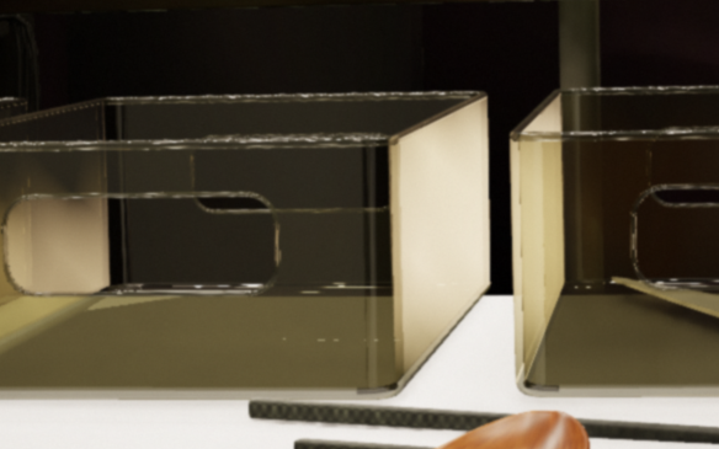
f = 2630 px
Does the spot at pixel [265, 79] fall at a range of less than 5 m from the camera? Yes.
I'm checking: the spot at pixel [49, 443] further than 0.3 m from the camera? Yes.
Need depth of the black chopstick located at [346, 412] from the camera. In metres, please. Roughly is fine. 0.73 m.
If I'm looking through this camera, how far away is the spot at pixel [445, 373], in metres? Roughly is fine. 0.83 m.
How far off is the smoky plastic basket located at [52, 235] from whoever took this picture, in metres? Roughly is fine. 0.95 m.
How far away from the viewer does the spot at pixel [229, 85] sit, in metres? Roughly is fine. 2.29 m.
